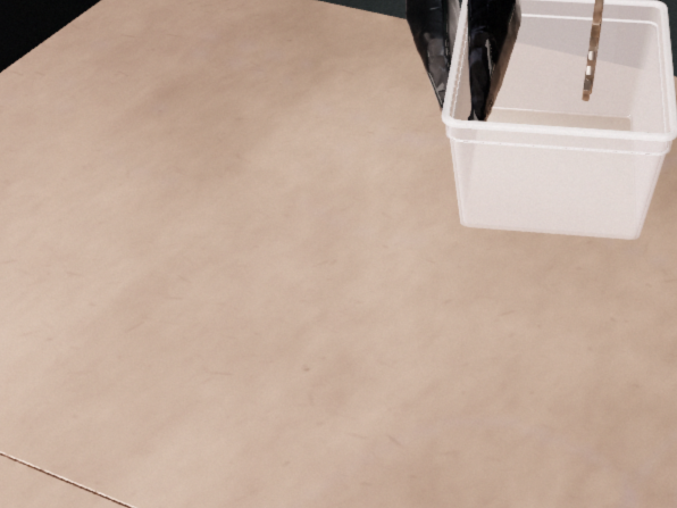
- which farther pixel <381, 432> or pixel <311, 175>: pixel <311, 175>
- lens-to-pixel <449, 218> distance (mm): 595
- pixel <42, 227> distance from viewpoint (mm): 603
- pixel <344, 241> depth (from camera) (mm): 585
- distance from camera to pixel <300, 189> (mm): 618
